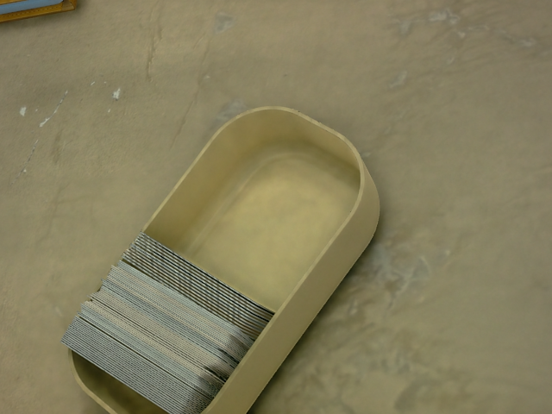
Query: Tell me the distance between the camera and the spot at column 354, row 289. Answer in a sentence.
Result: From where the picture was taken, the spot at column 354, row 289 is about 54.3 centimeters away.
Query: Which is nearer to us in this shot, the spot at column 146, row 8 or the spot at column 461, row 318? Answer in a sentence.
Result: Between the spot at column 146, row 8 and the spot at column 461, row 318, the one closer to the camera is the spot at column 461, row 318.
Query: Which is further off, the spot at column 534, row 18 or the spot at column 42, row 56? Answer in a sentence.
Result: Of the pair the spot at column 534, row 18 and the spot at column 42, row 56, the one farther out is the spot at column 42, row 56.
Query: How far apart are the spot at column 534, row 18 and the spot at column 354, row 289 in real space, point to point? Answer in a sentence.
Result: The Euclidean distance from the spot at column 534, row 18 to the spot at column 354, row 289 measures 19.1 centimeters.
